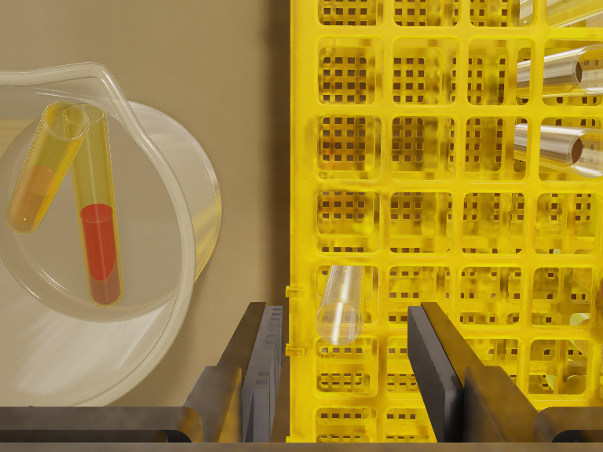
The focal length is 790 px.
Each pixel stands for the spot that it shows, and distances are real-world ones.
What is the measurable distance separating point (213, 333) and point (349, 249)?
2.27 inches

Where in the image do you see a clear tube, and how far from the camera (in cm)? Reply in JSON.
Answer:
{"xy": [334, 327], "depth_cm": 21.5}

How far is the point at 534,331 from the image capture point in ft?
0.711

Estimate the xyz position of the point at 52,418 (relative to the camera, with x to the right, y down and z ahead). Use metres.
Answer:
(-0.025, 0.019, 0.080)

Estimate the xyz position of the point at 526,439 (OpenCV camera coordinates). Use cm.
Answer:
(2.7, 2.6, 9.5)

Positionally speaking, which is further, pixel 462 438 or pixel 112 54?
pixel 112 54

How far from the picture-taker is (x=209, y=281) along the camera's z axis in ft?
0.930

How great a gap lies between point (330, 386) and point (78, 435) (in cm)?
21.3

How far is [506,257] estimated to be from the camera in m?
0.214

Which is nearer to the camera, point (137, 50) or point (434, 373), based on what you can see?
point (434, 373)

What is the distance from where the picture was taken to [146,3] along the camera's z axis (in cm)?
27.0

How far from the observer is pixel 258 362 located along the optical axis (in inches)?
5.42

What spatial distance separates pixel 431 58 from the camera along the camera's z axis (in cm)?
26.6

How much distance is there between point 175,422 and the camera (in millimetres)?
79

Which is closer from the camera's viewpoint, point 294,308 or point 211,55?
point 294,308

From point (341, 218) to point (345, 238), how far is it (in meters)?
0.031

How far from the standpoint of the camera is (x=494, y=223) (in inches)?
10.75

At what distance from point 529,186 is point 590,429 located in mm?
142
